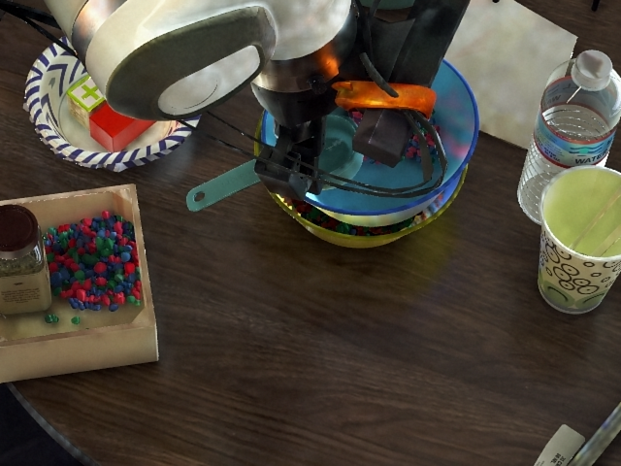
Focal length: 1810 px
- the wooden box near (80, 350) depth estimate: 1.42 m
- extra depth of the yellow bowl near (426, 217) over pixel (421, 69): 0.27 m
- pixel (21, 71) or pixel (221, 188) farther away: pixel (21, 71)
- pixel (348, 447) range from camera: 1.42 m
